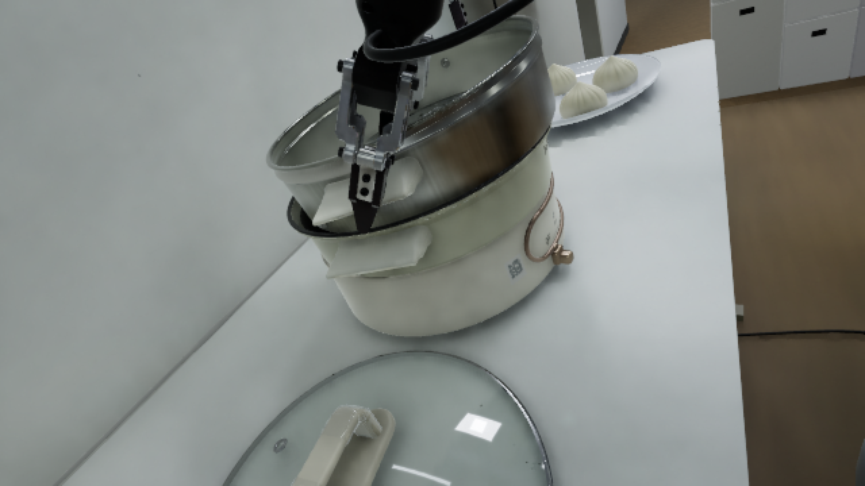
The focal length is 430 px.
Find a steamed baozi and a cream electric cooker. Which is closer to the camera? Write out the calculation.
Steamed baozi: at (611, 76), depth ≈ 75.5 cm
Cream electric cooker: at (511, 200), depth ≈ 37.3 cm
Comparison: 37.3 < 75.5
Answer: cream electric cooker
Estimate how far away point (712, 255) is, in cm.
39.3
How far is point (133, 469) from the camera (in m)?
0.435
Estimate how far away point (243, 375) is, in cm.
49.4
